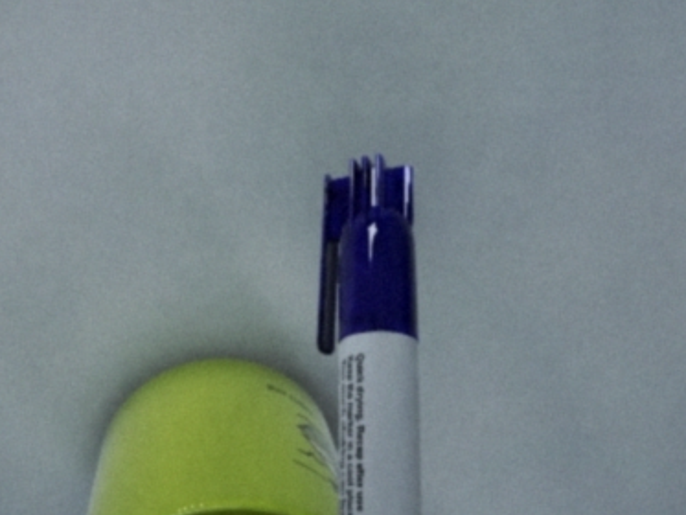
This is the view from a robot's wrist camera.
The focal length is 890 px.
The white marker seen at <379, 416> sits 16 centimeters from the camera.
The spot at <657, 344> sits 34 centimeters from the camera.
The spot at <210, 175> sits 29 centimeters from the camera.
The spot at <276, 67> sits 29 centimeters from the camera.
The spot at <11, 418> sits 31 centimeters from the camera.
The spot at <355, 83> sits 29 centimeters from the camera.
